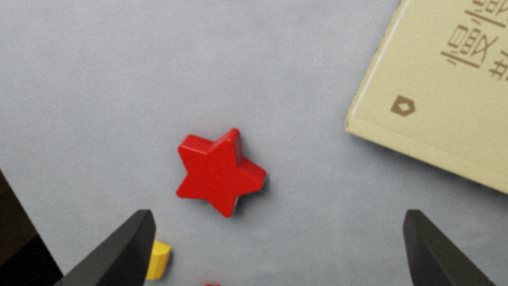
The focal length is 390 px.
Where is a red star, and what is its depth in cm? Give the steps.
Position in the image: (213, 180)
Edges: (186, 170), (266, 174)
Size in the image = sqrt((266 - 186)^2 + (174 - 170)^2) = 80 px
Physical size: about 5.5 cm
Distance from the camera = focal length * physical size / size in the image = 390 * 5.5 / 80 = 26.8 cm
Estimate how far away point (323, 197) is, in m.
0.28
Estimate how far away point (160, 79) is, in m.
0.26
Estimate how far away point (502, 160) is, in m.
0.22
